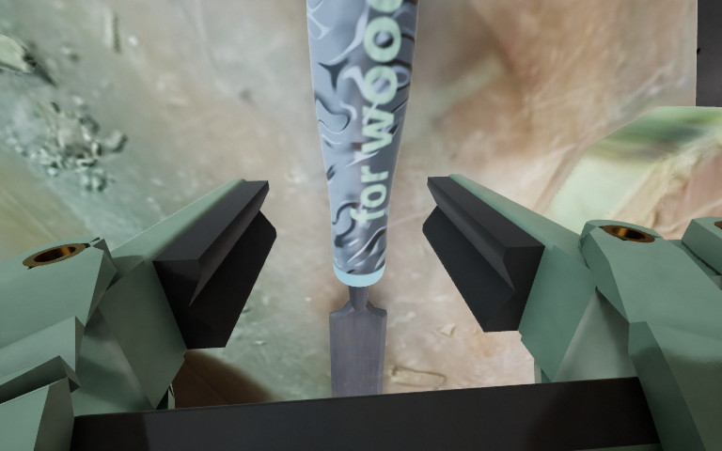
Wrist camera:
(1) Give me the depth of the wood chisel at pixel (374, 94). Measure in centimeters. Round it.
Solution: approximately 8 cm
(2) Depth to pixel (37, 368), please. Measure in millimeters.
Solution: approximately 21 mm
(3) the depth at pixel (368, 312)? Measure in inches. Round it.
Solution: approximately 6 in
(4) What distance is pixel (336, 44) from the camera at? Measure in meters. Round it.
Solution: approximately 0.07 m
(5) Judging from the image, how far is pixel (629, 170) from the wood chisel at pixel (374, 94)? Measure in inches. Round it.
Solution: approximately 4 in
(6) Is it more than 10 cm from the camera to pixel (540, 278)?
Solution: no
